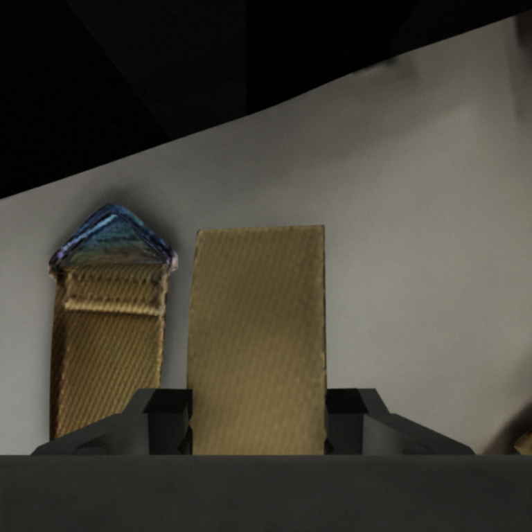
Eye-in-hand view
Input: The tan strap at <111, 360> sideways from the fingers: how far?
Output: About 55mm to the left, I think.
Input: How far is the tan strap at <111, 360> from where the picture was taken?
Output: Roughly 171mm.
